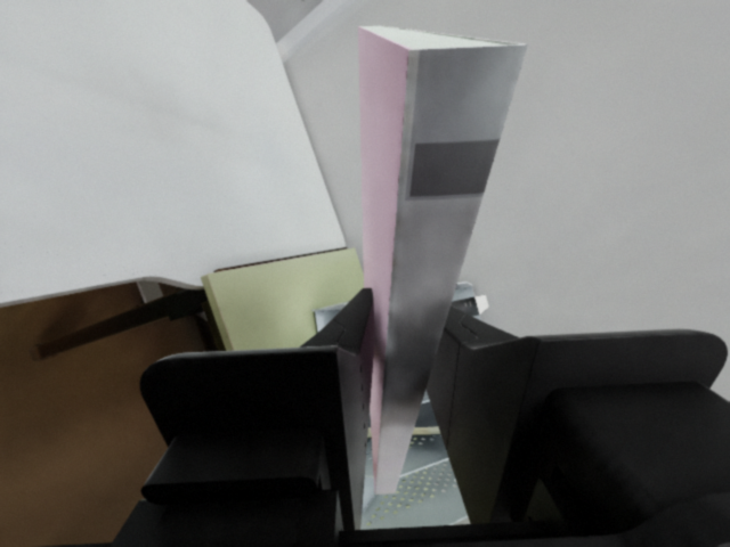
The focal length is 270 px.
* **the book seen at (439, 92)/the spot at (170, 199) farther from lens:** spot at (170, 199)
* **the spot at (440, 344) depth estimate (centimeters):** 7.1
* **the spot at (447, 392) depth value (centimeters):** 7.0
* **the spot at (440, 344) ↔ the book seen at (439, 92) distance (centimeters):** 6.0
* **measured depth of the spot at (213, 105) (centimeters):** 42.0
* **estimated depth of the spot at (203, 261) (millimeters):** 334
